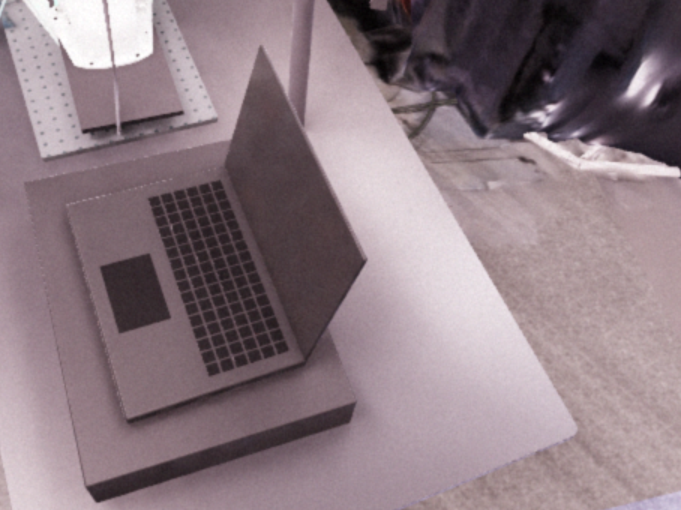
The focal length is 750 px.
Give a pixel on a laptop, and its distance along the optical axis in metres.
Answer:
[261, 264], 1.069 metres

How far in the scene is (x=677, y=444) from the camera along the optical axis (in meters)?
1.886

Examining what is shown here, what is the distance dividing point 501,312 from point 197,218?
0.491 metres

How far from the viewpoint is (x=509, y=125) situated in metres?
2.330

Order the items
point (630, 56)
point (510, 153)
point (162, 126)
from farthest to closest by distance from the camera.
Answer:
point (510, 153), point (630, 56), point (162, 126)

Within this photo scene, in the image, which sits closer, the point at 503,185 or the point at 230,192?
the point at 230,192

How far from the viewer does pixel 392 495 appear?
1.005 m

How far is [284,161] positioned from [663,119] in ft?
4.949

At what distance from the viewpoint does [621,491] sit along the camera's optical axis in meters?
1.806

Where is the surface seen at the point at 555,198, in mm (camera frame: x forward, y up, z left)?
(2280, 170, -651)

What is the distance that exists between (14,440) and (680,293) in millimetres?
1816

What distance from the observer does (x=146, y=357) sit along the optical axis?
97.6 centimetres

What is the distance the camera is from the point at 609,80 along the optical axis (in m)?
2.114

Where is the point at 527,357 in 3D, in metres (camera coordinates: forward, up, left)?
(1.141, -0.157, -0.284)

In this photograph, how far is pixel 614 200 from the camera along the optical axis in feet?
7.548

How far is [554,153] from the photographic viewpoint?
91.96 inches

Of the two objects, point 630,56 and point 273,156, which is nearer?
point 273,156

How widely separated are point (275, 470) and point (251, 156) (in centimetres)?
43.3
